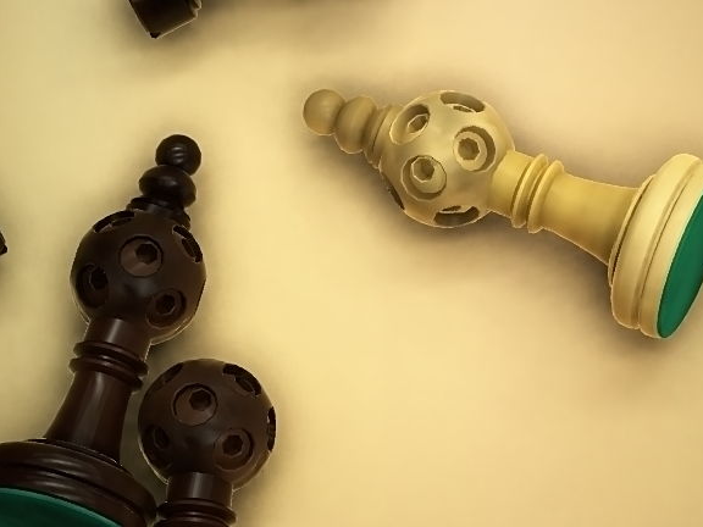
What distance is the light pawn at <677, 220> from the camera at? Report lengths in cm. Tell me briefly. 57.7 centimetres or so.
what is distance of pixel <420, 306> to the camera
Report lengths in cm. Answer in a sentence. It's about 60.6 centimetres away.
Tell me if pixel <261, 145> is nearer to the camera than 100 centimetres. Yes
In this picture, how far from the camera is the dark pawn at <155, 297>? Report lengths in cm. Tell me briefly. 59.0 centimetres or so.
